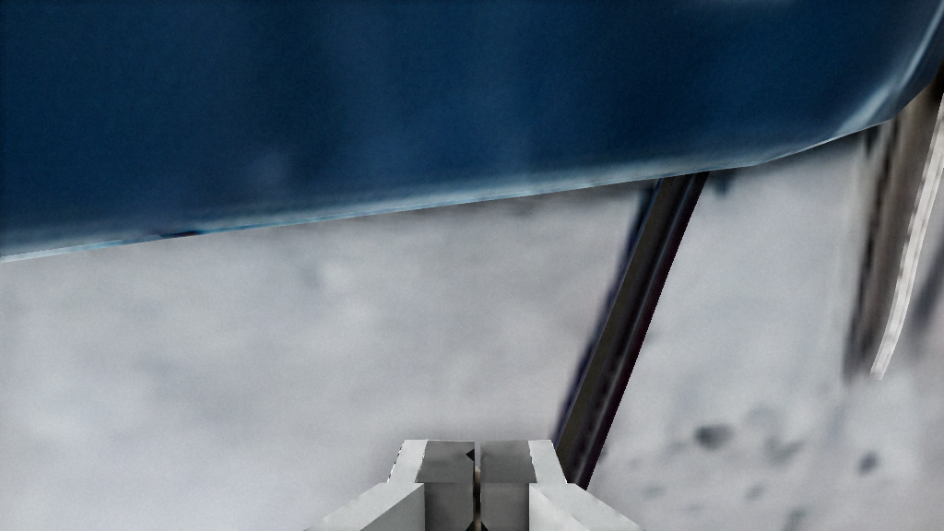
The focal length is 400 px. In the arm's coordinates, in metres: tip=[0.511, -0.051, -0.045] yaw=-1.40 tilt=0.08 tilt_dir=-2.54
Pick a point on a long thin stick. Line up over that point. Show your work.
Long thin stick: at (926, 205)
Spot straight below the gripper: (476, 428)
Offset right in the image ≈ 0.100 m
Offset up in the image ≈ 0.056 m
Image right, in the arm's axes = (cos(yaw), sin(yaw)) = (cos(-1.40), sin(-1.40)) = (0.170, -0.985)
Image up, in the arm's axes = (-sin(yaw), cos(yaw)) = (0.985, 0.170)
Move = offset right · image right + offset up · image up = 0.100 · (0.170, -0.985) + 0.056 · (0.985, 0.170) = (0.072, -0.089) m
Goal = tip + move = (0.511, -0.051) + (0.072, -0.089) = (0.583, -0.140) m
Distance to move = √(0.072² + (-0.089)²) = 0.114 m
Lined up already (within 0.02 m)? 0.114 ≥ 0.02, so no
